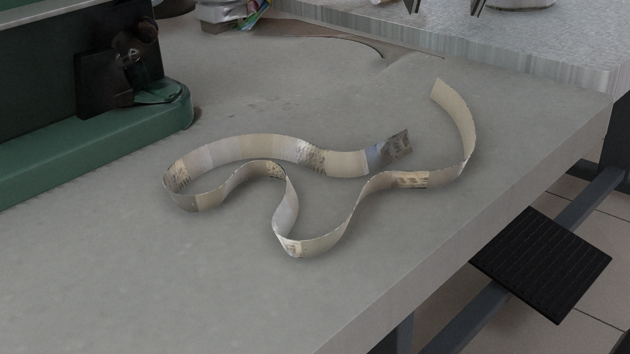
- What distance separates the cream measuring tape at pixel 349,165 from the camera?
- 39.8 cm
- depth check: the spot at pixel 46,57 vs the folded multicoloured scrap at pixel 254,12, which is farther
- the folded multicoloured scrap at pixel 254,12
- Find the distance between the spot at pixel 3,139 and the camera.
- 41.1 cm
- Any idea how far the cream measuring tape at pixel 349,165 is from the folded multicoloured scrap at pixel 254,12?
- 31.6 cm
- Now determine: the spot at pixel 577,245 or the spot at pixel 536,165, which is farther from the camera?
- the spot at pixel 577,245
- How far away from the viewer does the spot at pixel 74,284 sit?
- 32.4 cm
- Could you estimate how far the spot at pixel 104,90 is from the camera?
- 44.1 cm
- Give the depth of the spot at pixel 404,294 relative to the camera.
- 32.7 cm
